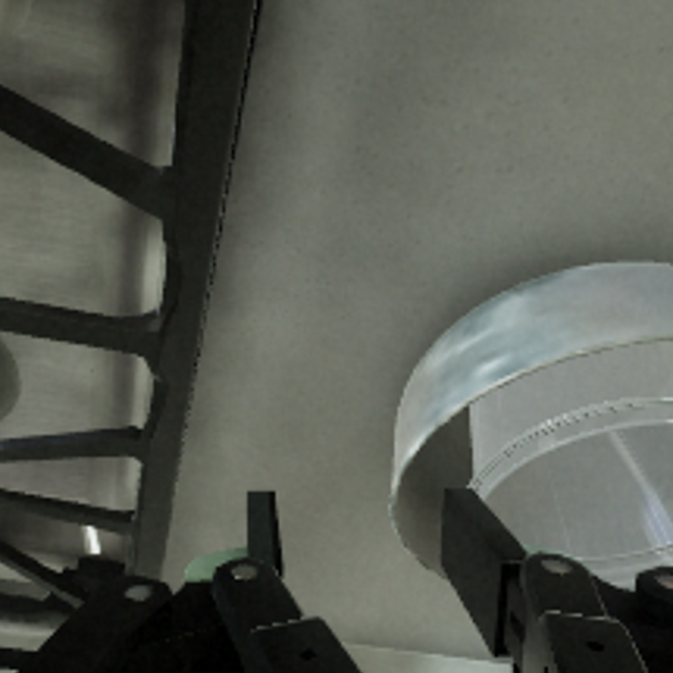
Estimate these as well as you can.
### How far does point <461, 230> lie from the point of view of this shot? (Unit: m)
0.269 m

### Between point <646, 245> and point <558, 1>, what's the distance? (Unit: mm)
107 mm

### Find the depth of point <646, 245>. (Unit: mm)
278 mm

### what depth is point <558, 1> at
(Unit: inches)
8.4 in

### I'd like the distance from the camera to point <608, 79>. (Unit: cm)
23.2 cm

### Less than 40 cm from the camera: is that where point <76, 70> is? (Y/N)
Y

